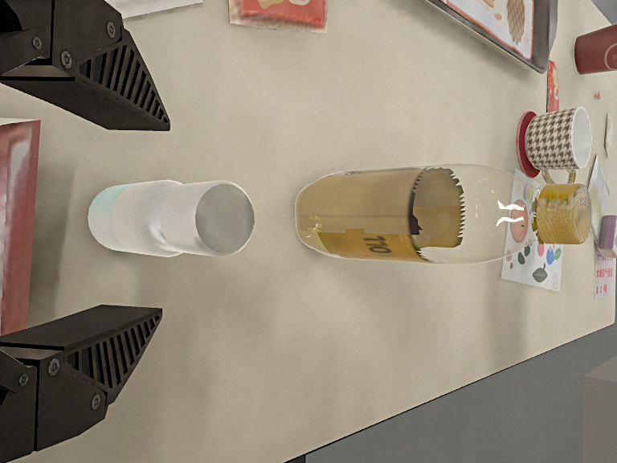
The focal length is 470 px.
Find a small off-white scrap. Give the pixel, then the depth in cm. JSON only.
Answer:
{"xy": [611, 128], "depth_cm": 89.8}

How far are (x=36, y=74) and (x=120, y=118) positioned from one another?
4.7 cm

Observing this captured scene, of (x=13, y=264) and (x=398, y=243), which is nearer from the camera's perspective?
(x=13, y=264)

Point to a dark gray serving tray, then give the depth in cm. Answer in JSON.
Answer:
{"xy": [545, 21], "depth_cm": 63.1}

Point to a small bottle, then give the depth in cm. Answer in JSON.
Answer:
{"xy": [127, 210], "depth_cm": 21.0}

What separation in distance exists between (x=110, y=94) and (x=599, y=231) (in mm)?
939

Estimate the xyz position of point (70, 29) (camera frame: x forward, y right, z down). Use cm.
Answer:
(12.7, -6.5, -5.5)

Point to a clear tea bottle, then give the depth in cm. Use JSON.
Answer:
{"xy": [459, 230], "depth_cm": 24.8}

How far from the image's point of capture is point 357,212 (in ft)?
0.963

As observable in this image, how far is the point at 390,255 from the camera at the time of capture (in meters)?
0.293

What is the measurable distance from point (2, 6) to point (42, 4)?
0.012 meters

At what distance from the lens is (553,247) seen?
0.713m

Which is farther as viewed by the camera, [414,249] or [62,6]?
[414,249]

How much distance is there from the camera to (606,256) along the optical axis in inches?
34.61

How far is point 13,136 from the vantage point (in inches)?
7.61

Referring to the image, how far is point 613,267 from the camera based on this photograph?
94.9 cm

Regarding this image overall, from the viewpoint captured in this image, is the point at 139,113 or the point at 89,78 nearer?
the point at 89,78

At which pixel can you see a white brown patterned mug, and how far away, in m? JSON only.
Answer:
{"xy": [545, 145], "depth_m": 0.596}

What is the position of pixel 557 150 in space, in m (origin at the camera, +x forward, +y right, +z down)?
(0.588, 0.313, -0.102)

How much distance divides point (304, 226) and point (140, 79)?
180 millimetres

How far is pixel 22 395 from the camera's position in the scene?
115 mm

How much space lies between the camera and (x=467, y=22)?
478 mm
